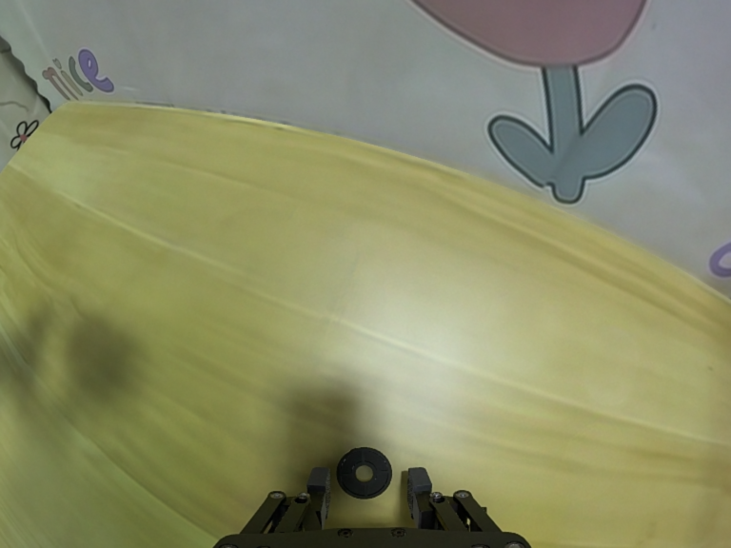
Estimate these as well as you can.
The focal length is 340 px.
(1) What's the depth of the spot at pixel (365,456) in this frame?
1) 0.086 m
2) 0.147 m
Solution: 2) 0.147 m
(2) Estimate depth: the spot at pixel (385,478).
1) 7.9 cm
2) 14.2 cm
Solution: 2) 14.2 cm
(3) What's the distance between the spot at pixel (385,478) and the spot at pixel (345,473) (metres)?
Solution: 0.020 m
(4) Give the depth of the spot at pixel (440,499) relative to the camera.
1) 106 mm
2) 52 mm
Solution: 1) 106 mm
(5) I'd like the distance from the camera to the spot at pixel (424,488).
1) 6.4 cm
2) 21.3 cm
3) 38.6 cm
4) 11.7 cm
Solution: 4) 11.7 cm
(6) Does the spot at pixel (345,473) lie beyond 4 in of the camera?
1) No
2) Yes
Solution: 2) Yes
